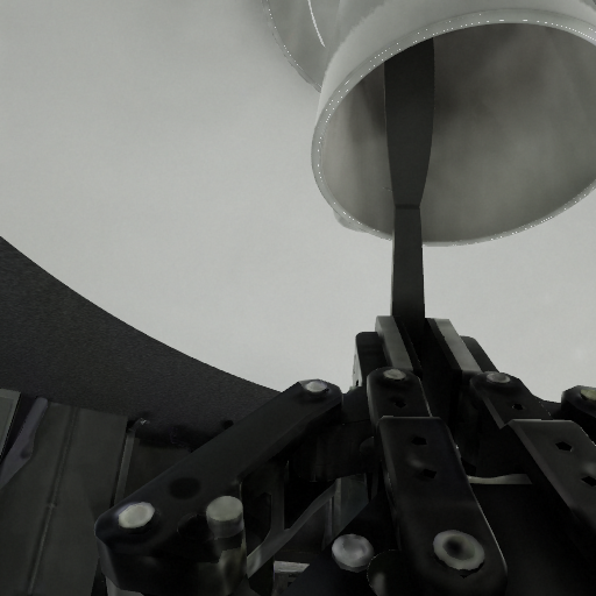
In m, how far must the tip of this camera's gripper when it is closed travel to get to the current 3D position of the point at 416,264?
0.026

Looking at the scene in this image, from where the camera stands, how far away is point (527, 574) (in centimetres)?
7.6

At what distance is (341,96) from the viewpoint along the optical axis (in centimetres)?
13.9

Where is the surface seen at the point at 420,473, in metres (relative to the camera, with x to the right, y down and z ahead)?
(0.019, 0.027, 0.085)

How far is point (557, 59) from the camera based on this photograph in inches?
7.04

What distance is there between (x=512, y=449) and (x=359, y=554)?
0.134 feet

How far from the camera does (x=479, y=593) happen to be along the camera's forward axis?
6.3cm

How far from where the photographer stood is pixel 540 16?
11.9cm

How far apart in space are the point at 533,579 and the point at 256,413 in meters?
0.056

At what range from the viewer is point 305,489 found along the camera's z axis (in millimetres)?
120

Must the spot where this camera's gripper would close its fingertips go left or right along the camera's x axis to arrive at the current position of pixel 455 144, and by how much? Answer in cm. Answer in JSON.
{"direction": "right", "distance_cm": 2.5}

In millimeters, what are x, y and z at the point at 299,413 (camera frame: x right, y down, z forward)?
(0, 23, 110)

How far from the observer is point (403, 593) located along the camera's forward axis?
66mm

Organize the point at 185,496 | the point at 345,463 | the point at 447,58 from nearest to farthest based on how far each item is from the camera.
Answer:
the point at 185,496 < the point at 345,463 < the point at 447,58

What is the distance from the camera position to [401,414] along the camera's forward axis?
0.108 m

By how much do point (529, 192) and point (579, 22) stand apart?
7.0 centimetres

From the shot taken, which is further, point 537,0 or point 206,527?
point 537,0

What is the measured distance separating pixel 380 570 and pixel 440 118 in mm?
182

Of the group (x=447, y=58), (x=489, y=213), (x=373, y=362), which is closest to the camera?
(x=373, y=362)

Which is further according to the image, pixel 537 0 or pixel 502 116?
pixel 502 116

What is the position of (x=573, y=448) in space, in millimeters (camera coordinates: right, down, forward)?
(46, 25, 92)

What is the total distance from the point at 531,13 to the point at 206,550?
0.123 meters

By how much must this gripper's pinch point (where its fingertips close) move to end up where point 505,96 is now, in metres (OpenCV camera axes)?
(0.042, -0.089, 0.031)

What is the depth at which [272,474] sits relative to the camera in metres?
0.100

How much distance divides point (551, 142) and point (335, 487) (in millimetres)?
133

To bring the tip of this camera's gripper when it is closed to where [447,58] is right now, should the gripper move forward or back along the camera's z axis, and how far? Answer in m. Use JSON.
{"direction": "forward", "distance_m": 0.053}

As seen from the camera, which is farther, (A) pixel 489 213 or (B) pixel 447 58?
(B) pixel 447 58
